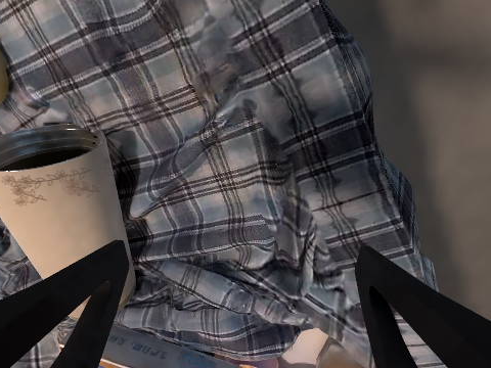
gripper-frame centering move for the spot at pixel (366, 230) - 92 mm right; 71 mm down
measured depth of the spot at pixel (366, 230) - 238 mm
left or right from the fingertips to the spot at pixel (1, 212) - left
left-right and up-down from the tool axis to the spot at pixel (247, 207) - 4 mm left; 68 mm down
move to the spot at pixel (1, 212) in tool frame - 171 mm left; 39 mm down; 84 mm forward
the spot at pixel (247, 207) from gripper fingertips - 145 mm
